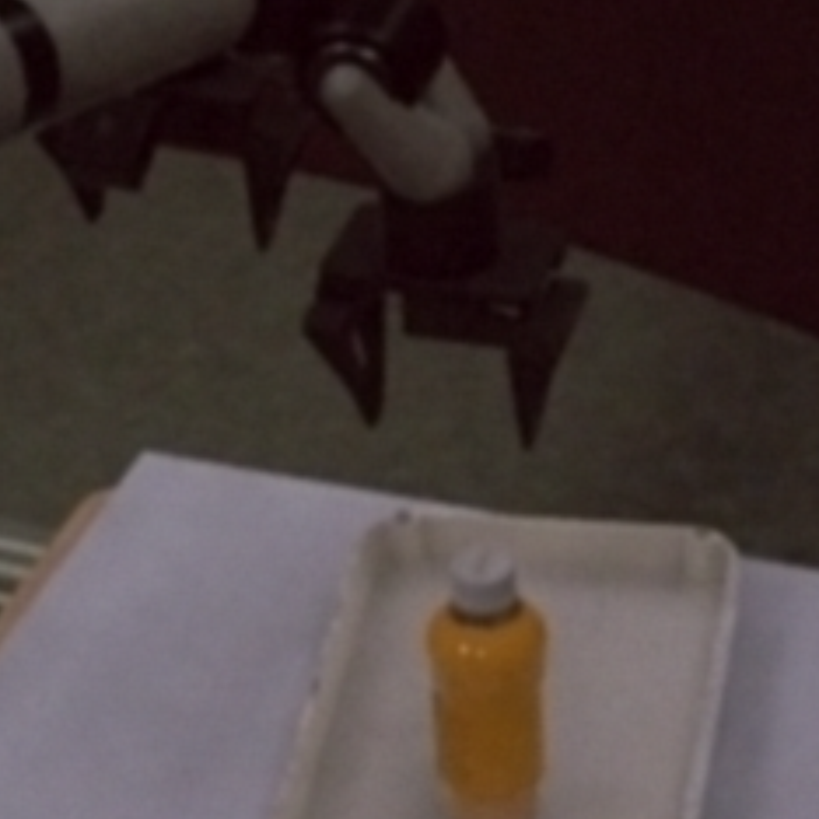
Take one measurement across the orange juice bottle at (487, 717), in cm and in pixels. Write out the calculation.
Actual span ≈ 5.4 cm
Edge pixels: (434, 717), (546, 717)
Span in pixels = 546 - 434 = 112 px
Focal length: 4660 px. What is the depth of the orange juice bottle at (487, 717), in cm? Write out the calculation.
Depth = focal length × actual span / span in pixels = 4660 × 5.4 / 112 = 224.7 cm
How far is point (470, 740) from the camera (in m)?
2.26
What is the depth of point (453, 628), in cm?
223.4
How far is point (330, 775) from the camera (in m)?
2.36
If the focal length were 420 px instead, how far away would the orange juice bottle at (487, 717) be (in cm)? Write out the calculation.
Depth = focal length × actual span / span in pixels = 420 × 5.4 / 112 = 20.2 cm
